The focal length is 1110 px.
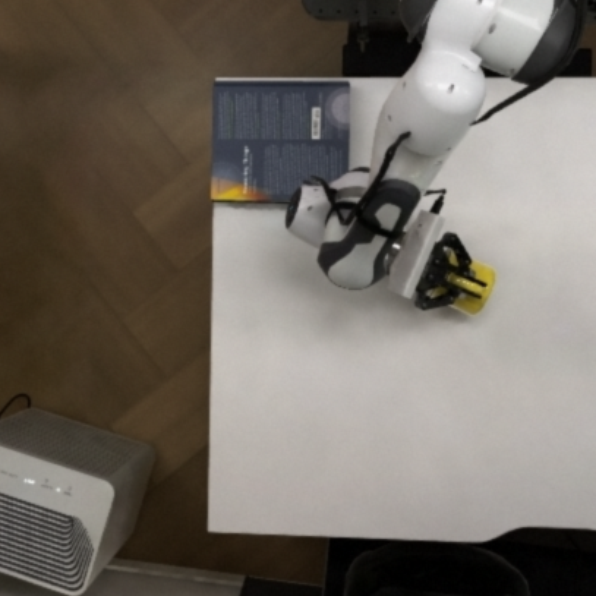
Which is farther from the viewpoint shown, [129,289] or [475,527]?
[129,289]

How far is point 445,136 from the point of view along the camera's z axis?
53.59 inches

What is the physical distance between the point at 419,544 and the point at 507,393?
31.6 cm

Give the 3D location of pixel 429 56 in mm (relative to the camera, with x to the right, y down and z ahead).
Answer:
(158, -290, 1330)

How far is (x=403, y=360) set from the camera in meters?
1.941

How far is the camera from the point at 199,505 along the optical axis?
105.86 inches

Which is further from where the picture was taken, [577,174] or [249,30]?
[249,30]

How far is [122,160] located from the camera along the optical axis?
2680 mm

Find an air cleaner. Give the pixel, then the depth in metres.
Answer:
(18, 510), 2.202 metres

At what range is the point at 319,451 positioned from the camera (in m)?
1.949

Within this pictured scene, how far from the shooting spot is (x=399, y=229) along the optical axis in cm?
149.3

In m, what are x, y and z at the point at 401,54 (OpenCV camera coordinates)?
(0.239, -0.558, 2.540)

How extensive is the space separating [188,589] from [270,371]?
2.728ft

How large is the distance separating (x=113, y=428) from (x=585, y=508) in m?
1.205

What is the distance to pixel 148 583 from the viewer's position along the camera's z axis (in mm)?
2562

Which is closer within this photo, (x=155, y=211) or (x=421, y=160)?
(x=421, y=160)

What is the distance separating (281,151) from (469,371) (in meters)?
0.496

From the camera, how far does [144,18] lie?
267.2cm
